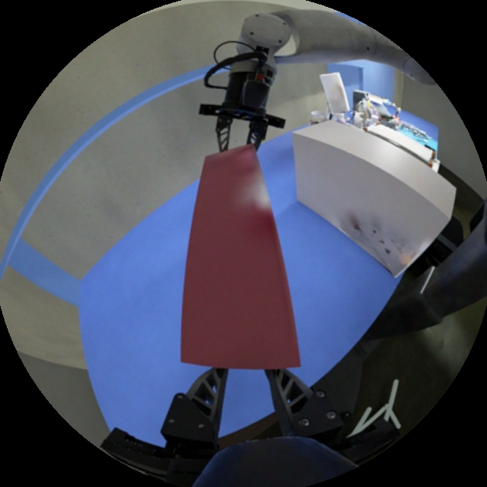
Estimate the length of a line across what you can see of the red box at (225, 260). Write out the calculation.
Actual span: about 8.7 cm
Endpoints: (185, 266), (282, 254)
Apparent span = sqrt((282 - 185)^2 + (266 - 254)^2) = 98 px
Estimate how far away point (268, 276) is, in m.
0.131
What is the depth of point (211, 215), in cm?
18.2
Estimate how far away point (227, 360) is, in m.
0.102
